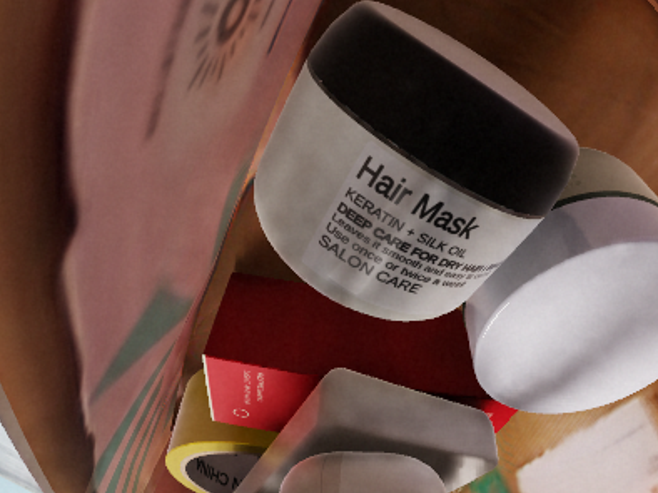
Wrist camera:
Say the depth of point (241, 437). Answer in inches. Approx. 5.6 inches
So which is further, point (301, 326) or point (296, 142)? Point (301, 326)
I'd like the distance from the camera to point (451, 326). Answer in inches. Approx. 5.4 inches
